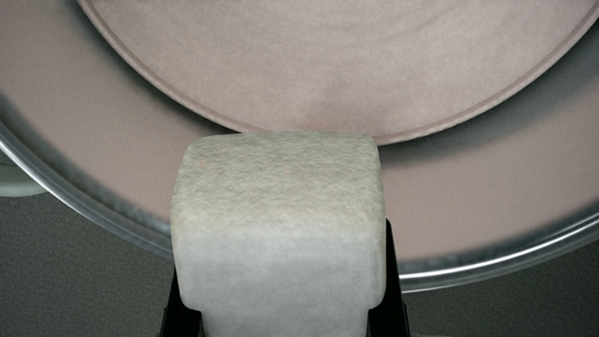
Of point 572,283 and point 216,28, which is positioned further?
point 572,283

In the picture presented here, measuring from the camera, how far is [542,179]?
9.06 inches

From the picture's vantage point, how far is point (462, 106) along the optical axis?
261mm

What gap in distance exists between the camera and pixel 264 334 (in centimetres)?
11.3

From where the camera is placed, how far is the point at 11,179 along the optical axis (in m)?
0.212

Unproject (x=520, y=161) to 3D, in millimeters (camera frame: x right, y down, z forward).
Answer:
(81, -2, 242)

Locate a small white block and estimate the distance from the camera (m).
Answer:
[295, 254], 0.102 m

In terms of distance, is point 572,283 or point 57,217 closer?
point 57,217

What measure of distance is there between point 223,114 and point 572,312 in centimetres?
30.8

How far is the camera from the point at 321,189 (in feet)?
0.343

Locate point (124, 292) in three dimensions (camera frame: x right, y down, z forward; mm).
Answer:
(-115, 81, 431)

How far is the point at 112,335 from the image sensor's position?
1.504 feet

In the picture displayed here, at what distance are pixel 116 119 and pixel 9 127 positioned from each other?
0.045m

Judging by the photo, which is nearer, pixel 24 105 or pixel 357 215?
pixel 357 215

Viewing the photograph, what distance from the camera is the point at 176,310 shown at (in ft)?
0.363

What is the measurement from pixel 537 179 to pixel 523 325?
25.5cm

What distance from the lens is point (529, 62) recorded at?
0.250 meters

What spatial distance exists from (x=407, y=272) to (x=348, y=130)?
0.069m
